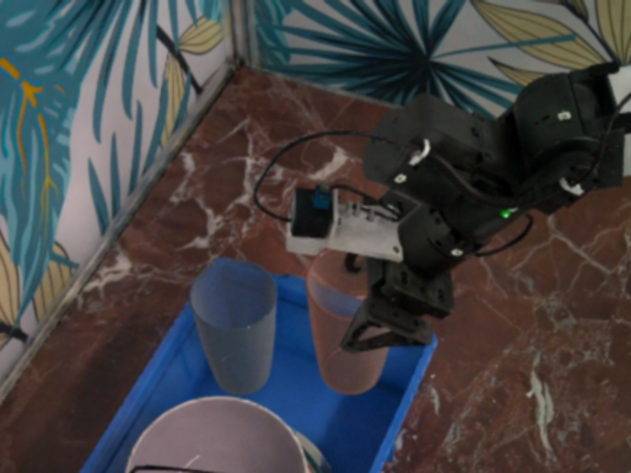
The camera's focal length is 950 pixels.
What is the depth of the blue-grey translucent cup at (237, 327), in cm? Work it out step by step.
Actual size ~ 7.5 cm
Edge pixels: (197, 327), (275, 327)
Size in pixels = 275 - 197 = 78 px
Depth = focal length * actual size / size in pixels = 950 * 7.5 / 78 = 91.3 cm
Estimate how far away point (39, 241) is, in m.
1.040
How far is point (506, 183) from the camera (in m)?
0.691
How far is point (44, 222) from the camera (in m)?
1.038
